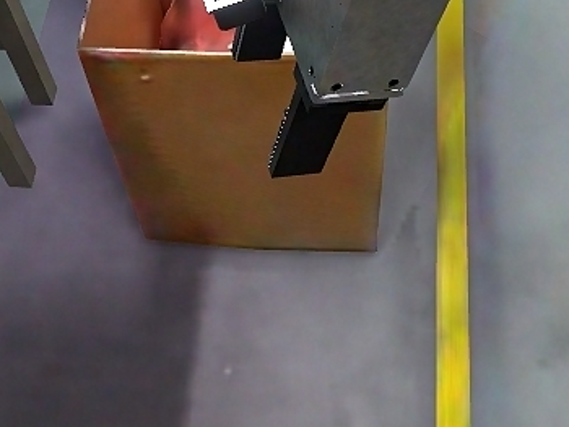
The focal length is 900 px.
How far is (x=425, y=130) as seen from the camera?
1.58 metres

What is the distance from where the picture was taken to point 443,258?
4.768 ft

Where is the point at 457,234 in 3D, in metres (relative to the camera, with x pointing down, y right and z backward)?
(0.035, 0.285, -1.474)

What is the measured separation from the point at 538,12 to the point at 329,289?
708 millimetres

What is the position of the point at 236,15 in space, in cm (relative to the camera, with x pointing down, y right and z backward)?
(-9.2, -2.2, -41.5)

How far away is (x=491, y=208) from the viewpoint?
58.90 inches

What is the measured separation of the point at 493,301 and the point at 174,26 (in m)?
0.68

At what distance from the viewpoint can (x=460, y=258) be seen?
1452 mm

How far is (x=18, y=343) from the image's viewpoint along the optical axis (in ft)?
4.64

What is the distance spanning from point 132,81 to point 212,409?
513 mm

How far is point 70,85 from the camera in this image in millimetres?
1668

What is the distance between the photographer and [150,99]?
1167 mm

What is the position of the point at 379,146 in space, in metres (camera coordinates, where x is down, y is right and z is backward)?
(-0.091, 0.130, -1.222)

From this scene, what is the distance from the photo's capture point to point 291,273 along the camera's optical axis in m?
1.45

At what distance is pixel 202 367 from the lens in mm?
1381
